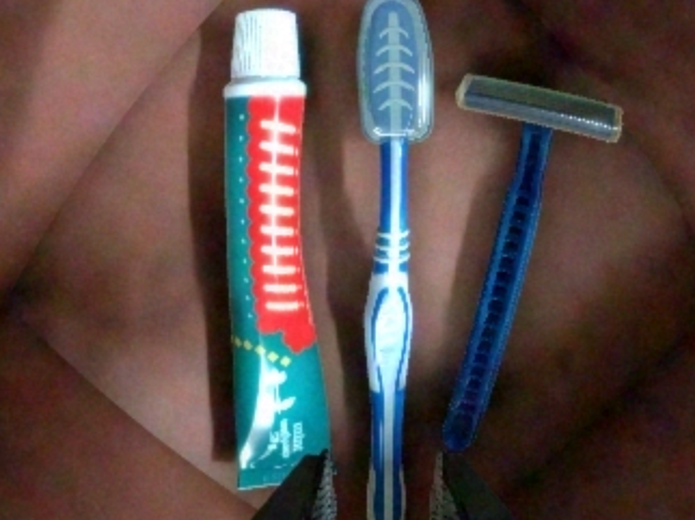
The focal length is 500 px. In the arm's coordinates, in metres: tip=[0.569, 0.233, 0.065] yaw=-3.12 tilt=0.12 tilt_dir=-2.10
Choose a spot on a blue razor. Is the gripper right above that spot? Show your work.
Blue razor: at (501, 277)
Going straight down, the gripper lands at: (372, 353)
Error right in the picture ≈ 0.037 m
Error up in the picture ≈ 0.020 m
Picture right, in the arm's axes = (cos(yaw), sin(yaw)) = (cos(-3.12), sin(-3.12)) = (-1.000, -0.022)
Picture up, in the arm's axes = (-sin(yaw), cos(yaw)) = (0.022, -1.000)
Move = error right * picture right + error up * picture up = 0.037 * (-1.000, -0.022) + 0.020 * (0.022, -1.000) = (-0.037, -0.021) m
New position = tip + move = (0.569, 0.233) + (-0.037, -0.021) = (0.532, 0.212) m
Distance to move = sqrt((-0.037)^2 + (-0.021)^2) = 0.043 m
Lined up (within 0.02 m)? 0.043 >= 0.02, so no
